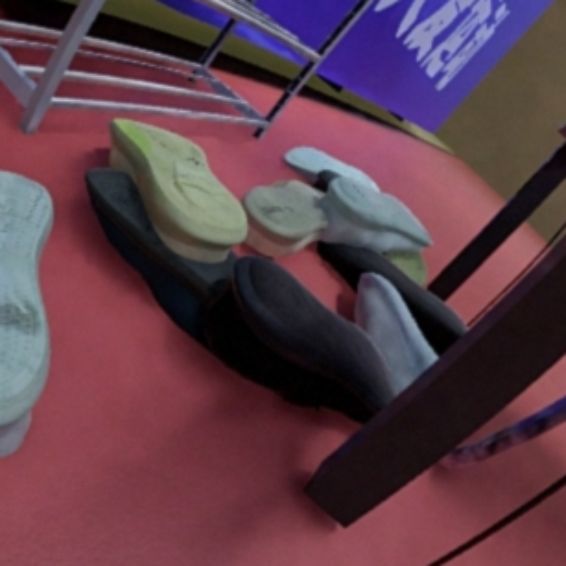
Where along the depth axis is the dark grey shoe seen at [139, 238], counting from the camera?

It's about 15.2 inches away.

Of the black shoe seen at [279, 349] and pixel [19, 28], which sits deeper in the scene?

Pixel [19, 28] is more distant.

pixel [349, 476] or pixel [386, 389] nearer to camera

pixel [349, 476]

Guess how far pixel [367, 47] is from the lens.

Roughly 71.8 inches.

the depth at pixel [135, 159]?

That's 17.1 inches.

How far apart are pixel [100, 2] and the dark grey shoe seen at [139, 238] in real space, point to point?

9.7 inches

